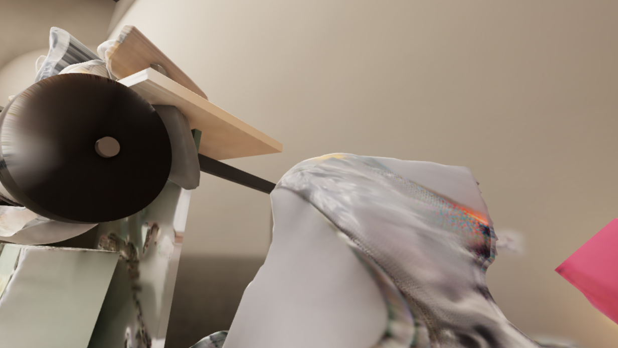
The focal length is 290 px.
[request] What's the depth to the dark round pulley at pixel (x=50, y=127)?
[reply] Around 34.1 centimeters
[request] What's the depth to the main shaft at pixel (x=112, y=149)?
[reply] Around 38.8 centimeters
[request] What's the depth to point (x=61, y=239)?
[reply] Around 38.2 centimeters
[request] What's the depth to point (x=413, y=340)?
[reply] Around 27.9 centimeters
